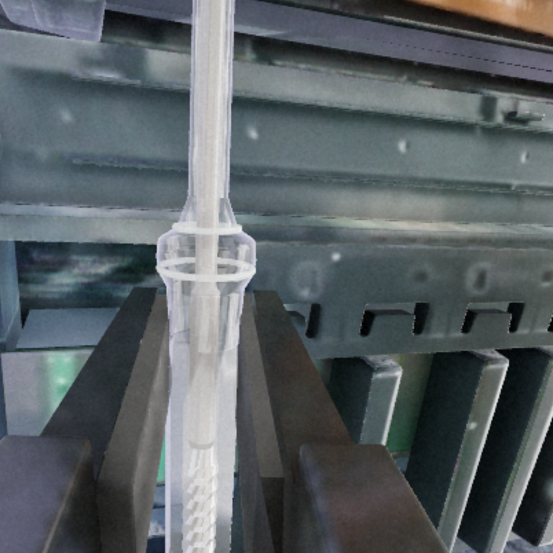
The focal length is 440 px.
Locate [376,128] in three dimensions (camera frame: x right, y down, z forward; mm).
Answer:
(30, -45, 147)

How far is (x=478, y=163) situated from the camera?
0.545 feet

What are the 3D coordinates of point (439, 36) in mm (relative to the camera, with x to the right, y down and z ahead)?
(60, -90, 186)

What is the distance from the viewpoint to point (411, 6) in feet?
0.652

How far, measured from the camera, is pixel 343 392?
0.499ft

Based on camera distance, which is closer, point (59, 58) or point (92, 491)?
point (92, 491)

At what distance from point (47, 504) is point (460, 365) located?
16.1 centimetres

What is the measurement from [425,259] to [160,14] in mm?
131

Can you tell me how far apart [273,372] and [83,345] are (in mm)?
99

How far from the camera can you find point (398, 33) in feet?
0.604

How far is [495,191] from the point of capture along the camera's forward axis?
0.548ft

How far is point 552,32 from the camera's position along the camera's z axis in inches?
8.93

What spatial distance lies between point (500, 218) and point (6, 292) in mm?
173

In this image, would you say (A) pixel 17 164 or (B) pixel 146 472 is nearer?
(B) pixel 146 472

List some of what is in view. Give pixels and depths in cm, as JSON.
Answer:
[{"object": "screwdriver", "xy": [198, 519], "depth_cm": 6.7}]

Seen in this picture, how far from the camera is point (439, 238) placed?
0.502ft

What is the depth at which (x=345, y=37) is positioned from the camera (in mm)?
190

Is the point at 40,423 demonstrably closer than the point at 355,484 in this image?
No
